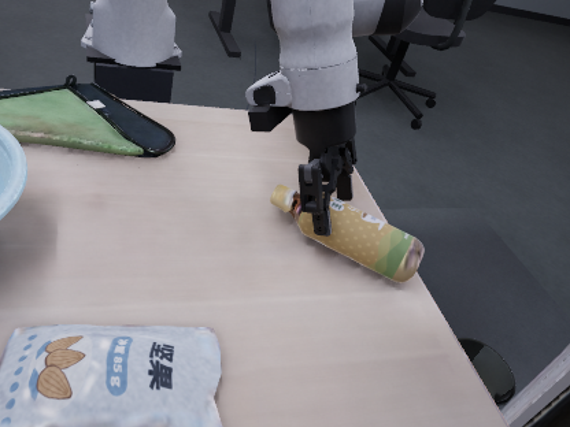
Say whether point (132, 130) is located less than 0.4 m from the camera that shot this.
Answer:
no
Which is nearest the camera out of point (250, 143) and the yellow tea bottle at (374, 249)?
Answer:
the yellow tea bottle at (374, 249)
What is the depth value of point (81, 158)?
Answer:
0.674 m
depth from camera for point (204, 225)
Answer:
0.633 m
So how far away from us is point (339, 8) in this picture?
Answer:
0.491 m
